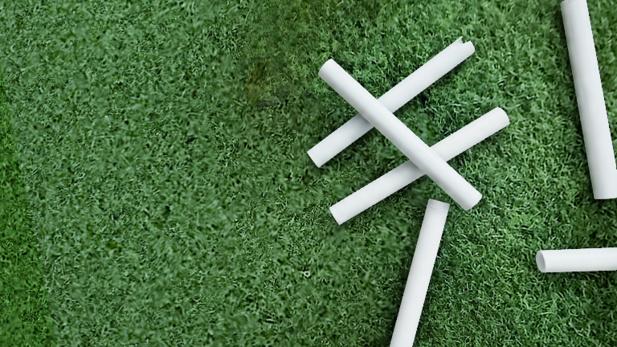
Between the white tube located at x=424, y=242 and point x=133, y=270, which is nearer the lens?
The white tube located at x=424, y=242
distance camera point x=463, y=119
577 mm
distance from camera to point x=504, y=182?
566 mm
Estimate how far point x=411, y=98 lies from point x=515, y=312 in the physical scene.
339 mm
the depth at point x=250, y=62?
629 mm
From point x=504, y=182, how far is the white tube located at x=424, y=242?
147 mm
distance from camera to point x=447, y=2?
586 mm
